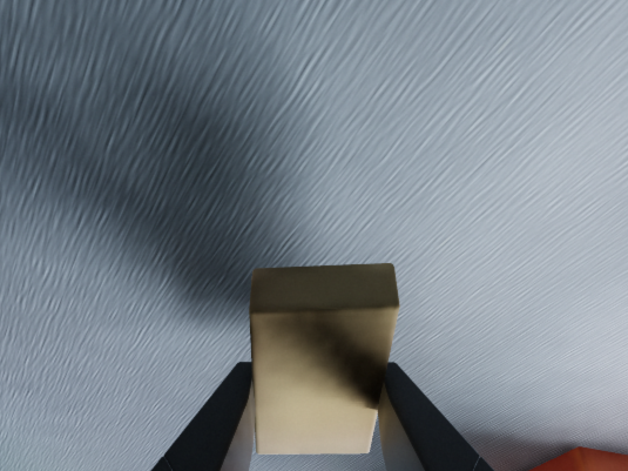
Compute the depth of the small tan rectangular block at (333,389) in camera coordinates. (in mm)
123 mm.
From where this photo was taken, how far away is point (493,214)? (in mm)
130 mm.
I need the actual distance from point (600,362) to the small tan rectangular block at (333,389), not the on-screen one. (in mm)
103 mm.
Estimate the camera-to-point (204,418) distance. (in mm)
106 mm.
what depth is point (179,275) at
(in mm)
146 mm.
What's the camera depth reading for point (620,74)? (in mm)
104 mm.
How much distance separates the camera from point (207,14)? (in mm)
95 mm.
